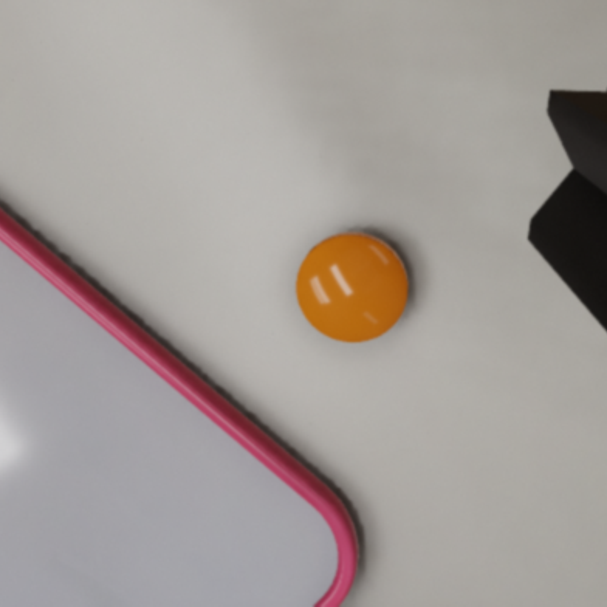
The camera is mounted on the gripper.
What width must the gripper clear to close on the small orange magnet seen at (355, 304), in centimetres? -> Around 3.0 cm, I'd say.
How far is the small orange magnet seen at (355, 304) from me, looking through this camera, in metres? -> I'd say 0.241 m.
